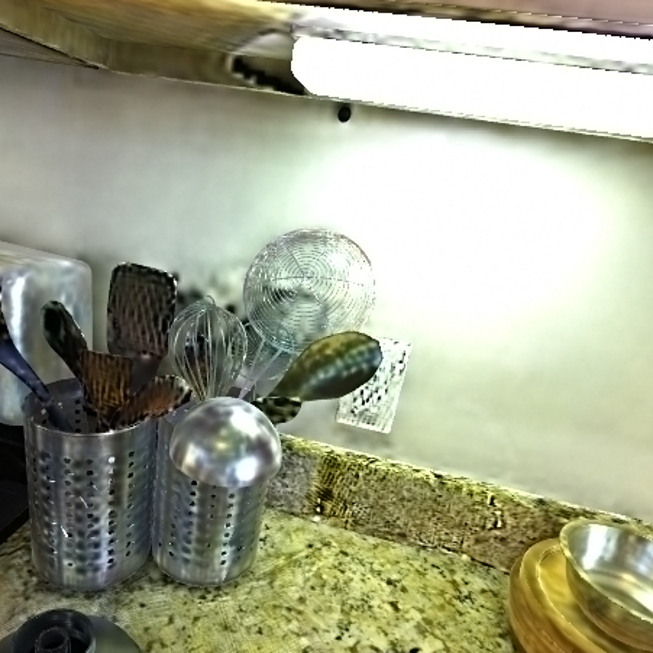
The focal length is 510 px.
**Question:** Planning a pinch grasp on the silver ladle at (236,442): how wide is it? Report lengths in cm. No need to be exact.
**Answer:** 8 cm

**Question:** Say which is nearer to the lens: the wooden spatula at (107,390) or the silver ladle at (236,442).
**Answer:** the silver ladle

